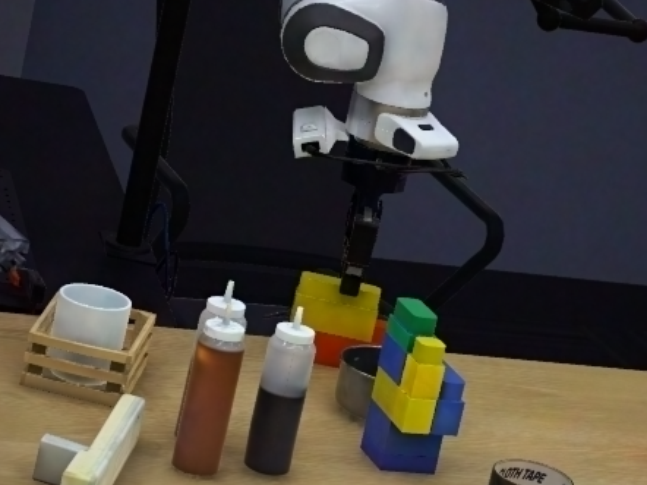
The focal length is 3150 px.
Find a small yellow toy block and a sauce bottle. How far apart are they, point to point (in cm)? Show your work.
Small yellow toy block: at (431, 372), depth ≈ 323.5 cm
Sauce bottle: at (210, 430), depth ≈ 314.2 cm
Offset in the image plane ≈ 22.7 cm
Depth offset = 323.5 - 314.2 = 9.3 cm
Straight-line distance = √(offset in the image plane² + depth offset²) = √(22.7² + 9.3²) = 24.5 cm
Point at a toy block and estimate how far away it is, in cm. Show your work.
Location: (390, 459)
Opposite edges: (360, 447), (434, 472)
Apparent size = √((434 - 360)² + (472 - 447)²) = 78 px
Physical size ≈ 8.6 cm
Depth = focal length × physical size / apparent size = 3150 × 8.6 / 78 = 347.3 cm
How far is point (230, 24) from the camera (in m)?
4.775
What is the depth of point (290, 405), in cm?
318.0
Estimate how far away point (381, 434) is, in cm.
329.6
